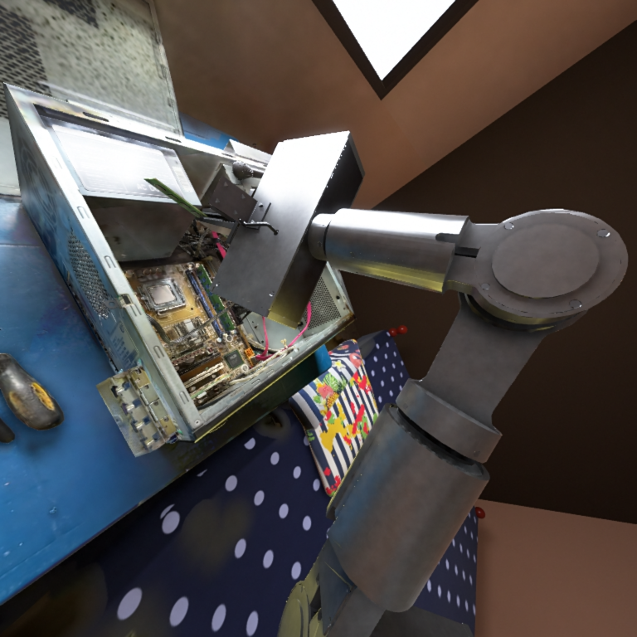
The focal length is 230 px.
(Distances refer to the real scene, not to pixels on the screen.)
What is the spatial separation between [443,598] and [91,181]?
5.604 feet

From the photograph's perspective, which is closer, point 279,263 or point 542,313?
point 542,313

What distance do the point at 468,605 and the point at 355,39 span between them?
2257mm

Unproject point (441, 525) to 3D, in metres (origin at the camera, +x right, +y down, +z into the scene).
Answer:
(0.068, 0.115, 0.125)

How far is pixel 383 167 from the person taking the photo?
49.27 inches

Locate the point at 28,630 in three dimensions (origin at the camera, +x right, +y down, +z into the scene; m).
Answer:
(-0.400, 0.430, 0.310)

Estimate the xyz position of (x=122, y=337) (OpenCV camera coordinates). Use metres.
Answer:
(-0.210, 0.020, 0.241)

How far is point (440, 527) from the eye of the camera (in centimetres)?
12.5

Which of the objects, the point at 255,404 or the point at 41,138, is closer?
the point at 41,138

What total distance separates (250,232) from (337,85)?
2.641 ft

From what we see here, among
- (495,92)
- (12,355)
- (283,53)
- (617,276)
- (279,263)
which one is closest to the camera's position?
(617,276)

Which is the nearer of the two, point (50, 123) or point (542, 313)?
point (542, 313)

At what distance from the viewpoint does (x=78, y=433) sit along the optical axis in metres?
0.28

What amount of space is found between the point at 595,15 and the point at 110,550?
6.975 feet

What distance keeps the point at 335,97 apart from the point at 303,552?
1.40m

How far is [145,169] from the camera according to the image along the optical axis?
10.89 inches

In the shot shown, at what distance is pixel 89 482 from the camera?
27.1cm

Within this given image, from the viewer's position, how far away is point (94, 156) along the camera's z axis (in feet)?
0.79

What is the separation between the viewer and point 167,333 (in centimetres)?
36.7

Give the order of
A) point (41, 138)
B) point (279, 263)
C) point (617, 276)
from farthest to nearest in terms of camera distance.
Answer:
point (41, 138)
point (279, 263)
point (617, 276)

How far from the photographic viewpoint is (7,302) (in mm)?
269

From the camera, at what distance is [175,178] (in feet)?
0.99

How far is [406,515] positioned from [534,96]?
6.399 feet
